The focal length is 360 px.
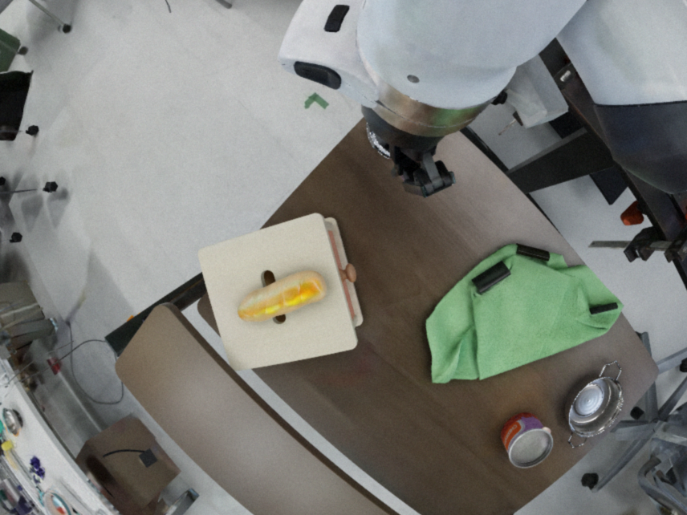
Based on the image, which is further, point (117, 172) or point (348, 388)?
point (117, 172)

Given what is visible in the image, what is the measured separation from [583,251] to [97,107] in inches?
83.28

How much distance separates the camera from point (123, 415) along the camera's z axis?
1.38m

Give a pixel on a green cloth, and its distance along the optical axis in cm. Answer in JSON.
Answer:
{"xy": [494, 325], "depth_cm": 44.2}

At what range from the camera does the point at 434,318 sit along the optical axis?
0.45 metres

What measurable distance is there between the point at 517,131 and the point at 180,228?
127.1 centimetres

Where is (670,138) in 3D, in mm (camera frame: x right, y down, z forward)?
(131, -45, 97)

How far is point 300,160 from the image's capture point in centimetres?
119.9

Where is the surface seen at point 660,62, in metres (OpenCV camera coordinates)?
(0.124, -0.073, 0.088)

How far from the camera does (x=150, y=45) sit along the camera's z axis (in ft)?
4.15

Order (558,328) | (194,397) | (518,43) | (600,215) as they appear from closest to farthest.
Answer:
(518,43), (194,397), (558,328), (600,215)

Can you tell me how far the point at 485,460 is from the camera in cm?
46.8

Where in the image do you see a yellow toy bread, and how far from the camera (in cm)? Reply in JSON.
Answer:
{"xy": [267, 297], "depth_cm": 35.9}

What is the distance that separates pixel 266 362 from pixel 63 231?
1.62 meters

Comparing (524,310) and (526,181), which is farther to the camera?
(526,181)

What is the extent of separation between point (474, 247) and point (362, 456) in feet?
1.14

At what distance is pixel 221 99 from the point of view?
48.35 inches

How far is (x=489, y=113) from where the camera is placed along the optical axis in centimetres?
110.0

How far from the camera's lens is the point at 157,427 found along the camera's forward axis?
135.1cm

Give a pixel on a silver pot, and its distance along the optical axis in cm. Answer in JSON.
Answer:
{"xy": [593, 391], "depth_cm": 43.8}
